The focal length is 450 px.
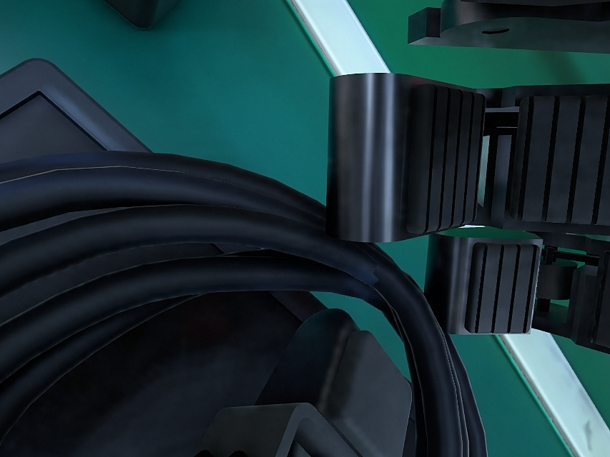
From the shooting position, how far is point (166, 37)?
253mm

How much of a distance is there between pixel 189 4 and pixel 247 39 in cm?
3.8

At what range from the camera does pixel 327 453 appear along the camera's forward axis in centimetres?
7.2

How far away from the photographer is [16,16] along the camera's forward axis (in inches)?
8.67

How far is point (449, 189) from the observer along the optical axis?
0.220ft

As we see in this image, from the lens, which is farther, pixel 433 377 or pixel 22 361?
pixel 433 377

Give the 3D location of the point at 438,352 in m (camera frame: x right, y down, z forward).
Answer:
(0.026, 0.024, 0.088)

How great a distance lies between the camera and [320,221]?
84mm

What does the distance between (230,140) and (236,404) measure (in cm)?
17.9

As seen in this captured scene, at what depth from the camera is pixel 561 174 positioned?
0.075m

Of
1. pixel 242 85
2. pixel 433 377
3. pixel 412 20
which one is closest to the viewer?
pixel 412 20

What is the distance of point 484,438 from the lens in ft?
0.350

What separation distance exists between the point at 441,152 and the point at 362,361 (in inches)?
1.45

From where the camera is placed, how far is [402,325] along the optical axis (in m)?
0.092

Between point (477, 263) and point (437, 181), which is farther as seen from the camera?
point (477, 263)

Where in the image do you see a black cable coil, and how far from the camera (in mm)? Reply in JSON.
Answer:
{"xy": [451, 426], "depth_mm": 85}

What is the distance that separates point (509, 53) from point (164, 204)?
408 mm

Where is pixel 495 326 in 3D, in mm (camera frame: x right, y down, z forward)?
(43, 22, 102)
